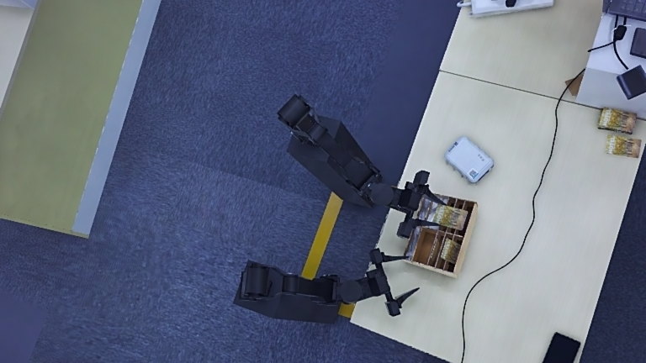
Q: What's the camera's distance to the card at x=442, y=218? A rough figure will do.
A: 1.7 m
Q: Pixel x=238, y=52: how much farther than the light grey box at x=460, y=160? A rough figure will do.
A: 1.2 m
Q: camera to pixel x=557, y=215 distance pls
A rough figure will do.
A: 1.7 m
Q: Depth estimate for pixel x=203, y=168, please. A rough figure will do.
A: 2.9 m
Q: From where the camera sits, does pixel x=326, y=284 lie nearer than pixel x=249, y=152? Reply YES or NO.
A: YES
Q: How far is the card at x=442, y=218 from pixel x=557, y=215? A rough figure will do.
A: 0.3 m
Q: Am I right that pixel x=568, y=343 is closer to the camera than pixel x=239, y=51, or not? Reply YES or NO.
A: YES
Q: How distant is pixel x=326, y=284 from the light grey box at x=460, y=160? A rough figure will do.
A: 0.5 m
